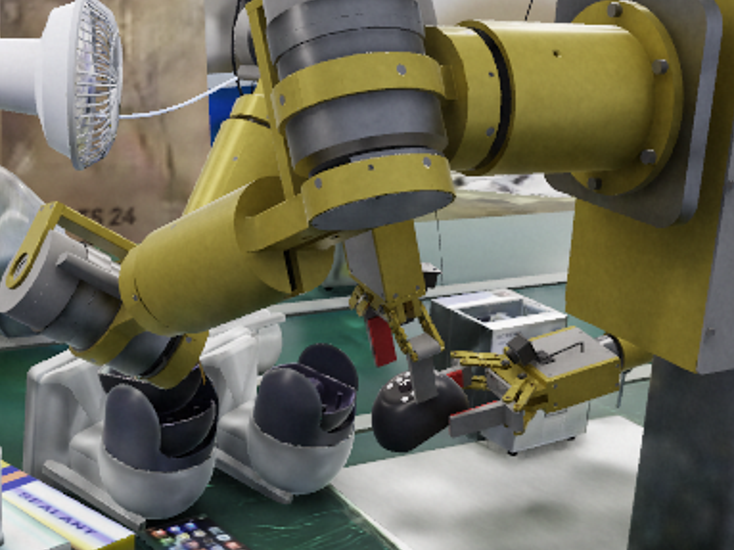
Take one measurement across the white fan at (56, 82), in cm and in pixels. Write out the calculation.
Actual span ≈ 11.8 cm
Edges: (35, 38), (94, 162)
Apparent span = √((94 - 35)² + (162 - 38)²) = 137 px
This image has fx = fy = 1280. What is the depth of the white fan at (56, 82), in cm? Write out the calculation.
Depth = focal length × actual span / apparent span = 1280 × 11.8 / 137 = 110.2 cm
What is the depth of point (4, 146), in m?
2.464
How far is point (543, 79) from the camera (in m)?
0.827
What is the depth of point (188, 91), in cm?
264.7
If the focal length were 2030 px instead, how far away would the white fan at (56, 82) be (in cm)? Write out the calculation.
Depth = focal length × actual span / apparent span = 2030 × 11.8 / 137 = 174.8 cm
